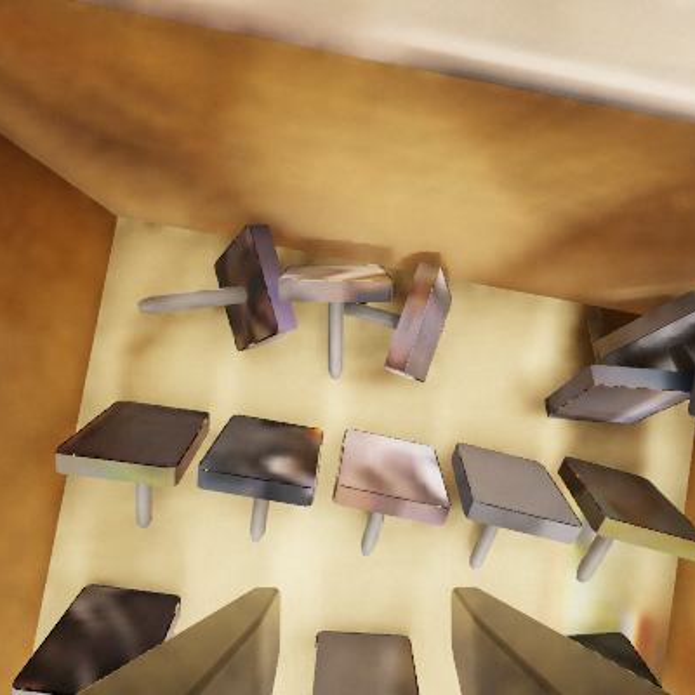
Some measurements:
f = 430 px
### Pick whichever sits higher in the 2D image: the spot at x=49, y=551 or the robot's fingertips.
The spot at x=49, y=551 is higher in the 2D image.

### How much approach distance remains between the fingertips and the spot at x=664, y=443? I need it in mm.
15 millimeters or so.

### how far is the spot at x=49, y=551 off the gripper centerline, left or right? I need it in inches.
2.3 inches left or so.

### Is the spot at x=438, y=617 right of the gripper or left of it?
I'm going with right.

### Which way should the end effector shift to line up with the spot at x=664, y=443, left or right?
From what I can see, right.

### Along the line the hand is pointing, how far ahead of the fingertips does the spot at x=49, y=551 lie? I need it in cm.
0.8 centimeters.

